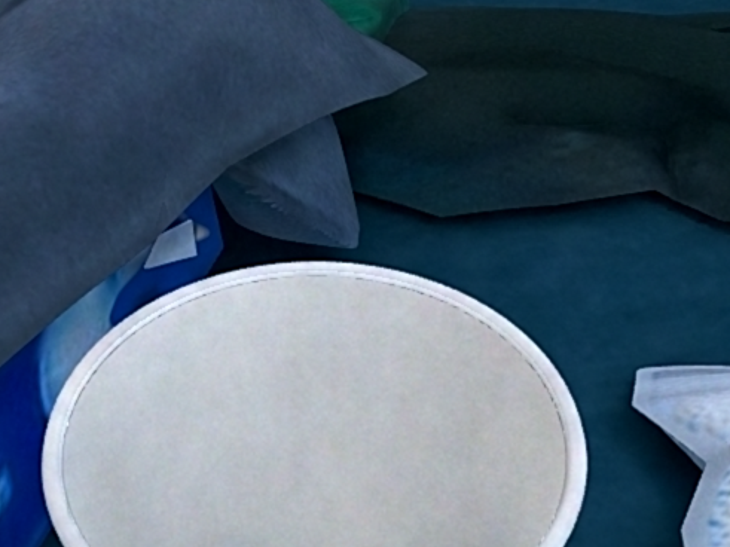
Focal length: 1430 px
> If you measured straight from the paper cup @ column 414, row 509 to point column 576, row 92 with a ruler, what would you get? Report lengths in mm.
I get 164 millimetres.
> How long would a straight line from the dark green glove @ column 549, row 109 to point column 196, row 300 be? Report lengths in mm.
Somewhere around 180 millimetres.
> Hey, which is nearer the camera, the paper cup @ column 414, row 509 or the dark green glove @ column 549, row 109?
the paper cup
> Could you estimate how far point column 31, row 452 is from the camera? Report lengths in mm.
272 millimetres.
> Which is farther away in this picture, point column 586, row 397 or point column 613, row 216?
Point column 613, row 216 lies farther out.
